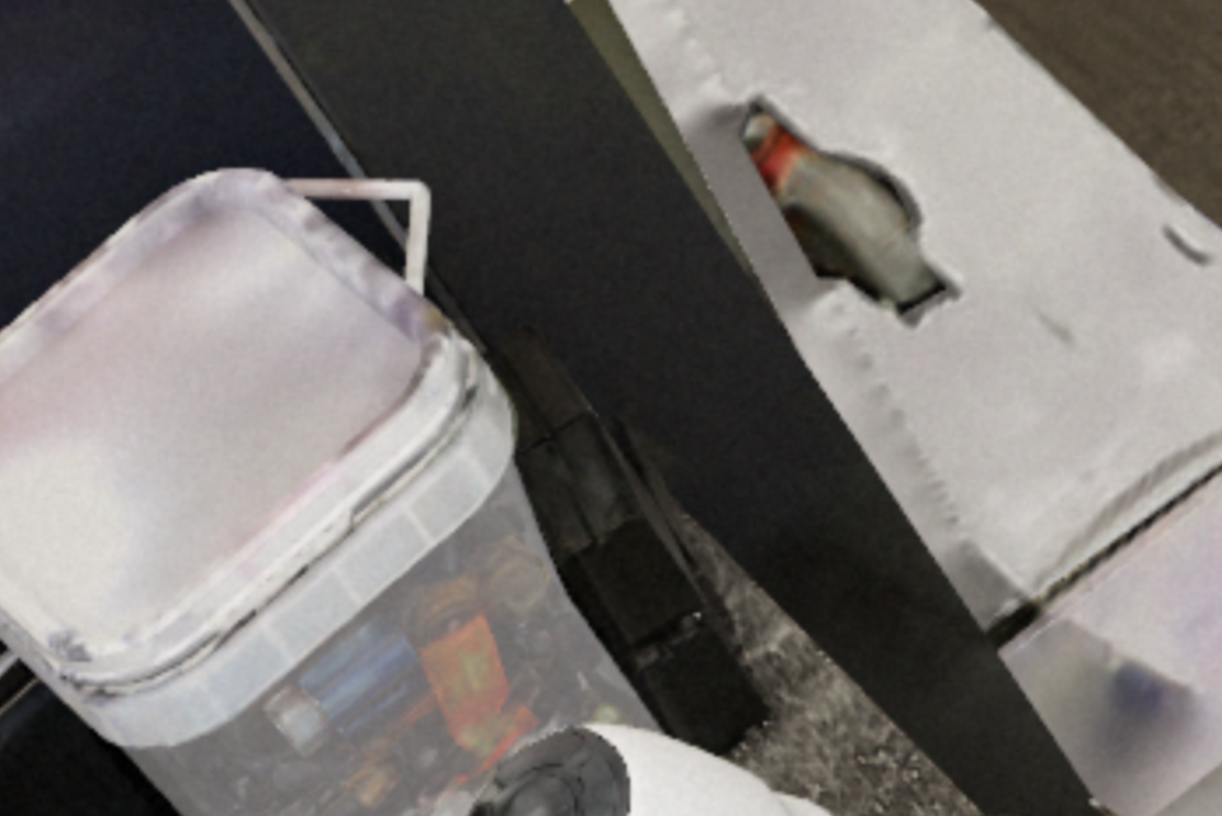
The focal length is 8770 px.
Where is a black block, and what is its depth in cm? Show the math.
Pixel: (635, 600)
Edges: (549, 441), (668, 635)
Size in the image = √((668 - 549)² + (635 - 441)²) = 228 px
Real size ≈ 8.9 cm
Distance = focal length × real size / size in the image = 8770 × 8.9 / 228 = 342.3 cm
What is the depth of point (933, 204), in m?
4.276
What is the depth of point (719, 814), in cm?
283.6
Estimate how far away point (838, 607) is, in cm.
369.7
